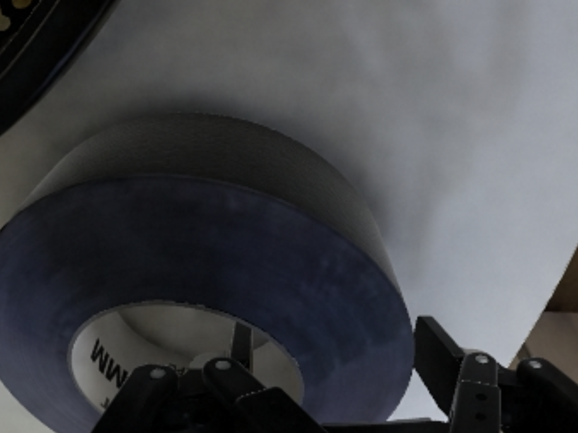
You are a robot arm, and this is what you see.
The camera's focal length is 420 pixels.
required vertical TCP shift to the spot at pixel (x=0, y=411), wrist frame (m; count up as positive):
-0.091
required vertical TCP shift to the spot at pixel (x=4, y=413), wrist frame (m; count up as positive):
-0.092
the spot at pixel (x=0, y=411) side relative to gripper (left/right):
left
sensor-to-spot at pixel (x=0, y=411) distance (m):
0.238
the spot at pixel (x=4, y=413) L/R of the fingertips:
left
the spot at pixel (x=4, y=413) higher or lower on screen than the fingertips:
lower
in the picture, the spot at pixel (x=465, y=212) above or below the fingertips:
above
